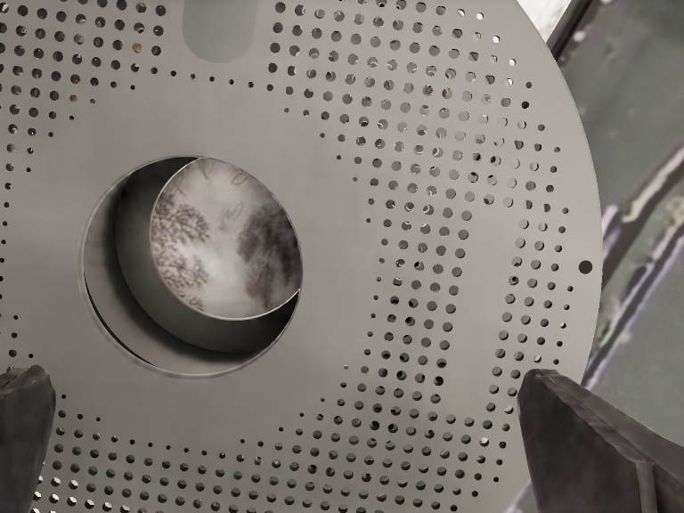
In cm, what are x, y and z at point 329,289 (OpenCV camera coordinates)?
(-0.3, 0.8, 19.6)

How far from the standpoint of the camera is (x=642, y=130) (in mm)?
254

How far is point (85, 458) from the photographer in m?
0.204

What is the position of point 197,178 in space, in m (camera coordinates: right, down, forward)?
(-0.047, -0.025, 0.261)

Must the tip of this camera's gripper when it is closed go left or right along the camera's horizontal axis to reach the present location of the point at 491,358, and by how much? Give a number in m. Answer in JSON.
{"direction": "right", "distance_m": 0.046}

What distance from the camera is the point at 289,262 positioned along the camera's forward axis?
0.867ft

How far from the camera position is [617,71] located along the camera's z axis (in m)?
0.252

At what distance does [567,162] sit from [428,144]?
33 millimetres

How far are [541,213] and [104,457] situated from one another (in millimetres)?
125

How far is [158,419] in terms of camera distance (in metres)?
0.202

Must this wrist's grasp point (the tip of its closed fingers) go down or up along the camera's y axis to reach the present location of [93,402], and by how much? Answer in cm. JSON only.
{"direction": "down", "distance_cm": 1.9}

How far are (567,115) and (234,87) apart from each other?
7.9 cm

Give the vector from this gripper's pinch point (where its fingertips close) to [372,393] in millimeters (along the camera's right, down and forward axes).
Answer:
(17, 17, 59)

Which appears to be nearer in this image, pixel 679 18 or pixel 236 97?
pixel 236 97

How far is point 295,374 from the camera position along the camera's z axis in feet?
0.655

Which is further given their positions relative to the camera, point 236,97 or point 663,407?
point 663,407

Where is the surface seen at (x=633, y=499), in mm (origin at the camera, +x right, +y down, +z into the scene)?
(37, 31, 101)

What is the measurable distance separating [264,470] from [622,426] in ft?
0.368

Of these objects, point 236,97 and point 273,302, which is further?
point 273,302

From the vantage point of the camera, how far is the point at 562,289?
19.4cm

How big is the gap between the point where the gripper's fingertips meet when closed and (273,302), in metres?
0.127

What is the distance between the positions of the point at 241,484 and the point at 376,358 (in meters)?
0.048

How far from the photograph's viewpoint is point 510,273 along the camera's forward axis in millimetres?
194

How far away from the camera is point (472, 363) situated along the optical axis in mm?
198

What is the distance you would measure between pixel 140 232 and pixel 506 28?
0.135 m
